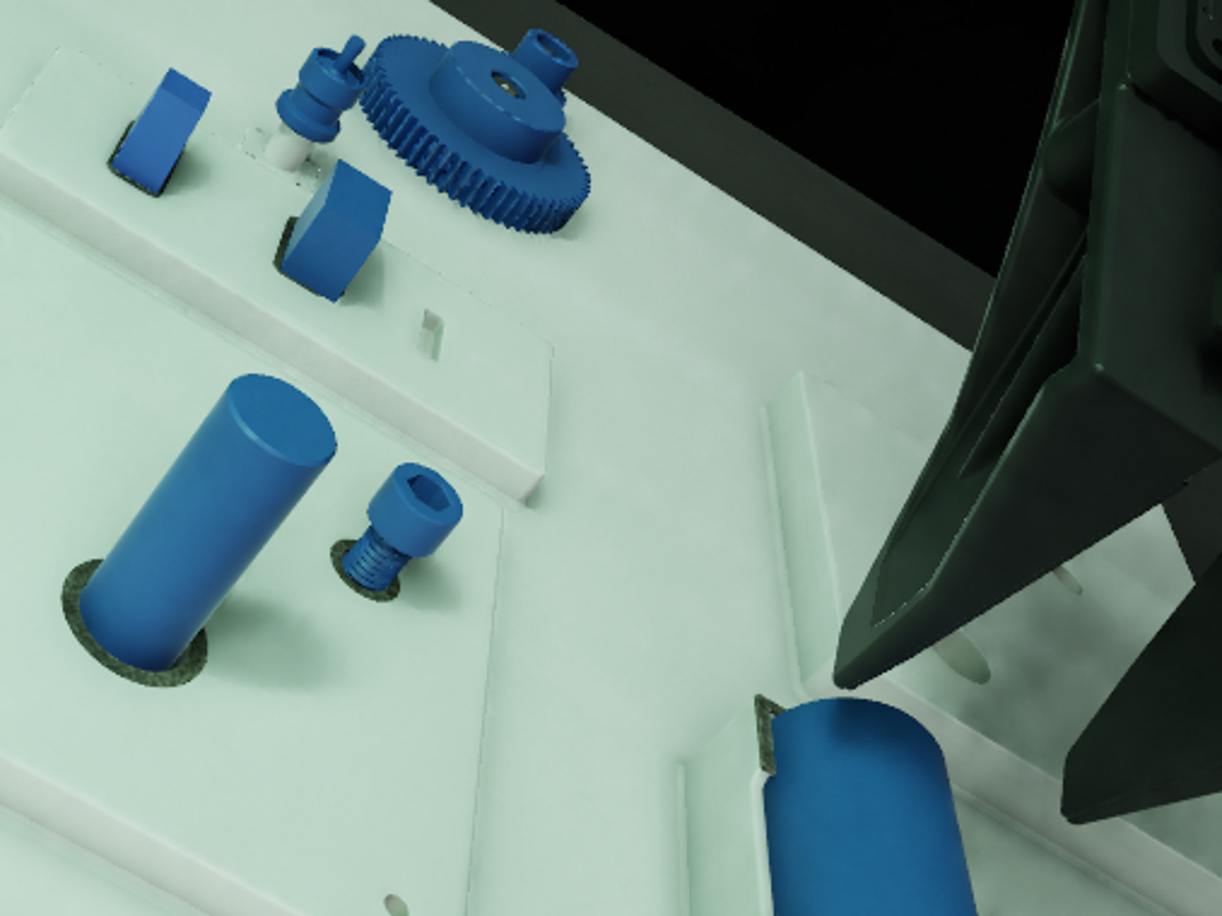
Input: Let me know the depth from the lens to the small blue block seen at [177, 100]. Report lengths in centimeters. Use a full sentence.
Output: The estimated depth of the small blue block seen at [177, 100] from the camera is 33.7 centimetres.
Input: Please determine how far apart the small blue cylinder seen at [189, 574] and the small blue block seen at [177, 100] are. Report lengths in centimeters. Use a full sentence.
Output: The actual distance between the small blue cylinder seen at [189, 574] and the small blue block seen at [177, 100] is close to 12.4 centimetres.
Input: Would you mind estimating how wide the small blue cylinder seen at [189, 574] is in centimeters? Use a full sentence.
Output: A grasp on the small blue cylinder seen at [189, 574] requires a jaw opening of about 1.6 centimetres.
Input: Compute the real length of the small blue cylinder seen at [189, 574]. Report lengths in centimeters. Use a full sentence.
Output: Lengthwise, the small blue cylinder seen at [189, 574] comes in at around 4.4 centimetres.
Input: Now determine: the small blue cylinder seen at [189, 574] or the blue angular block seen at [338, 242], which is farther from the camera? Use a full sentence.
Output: Checking the small blue cylinder seen at [189, 574] against the blue angular block seen at [338, 242], the farther from the camera turns out to be the blue angular block.
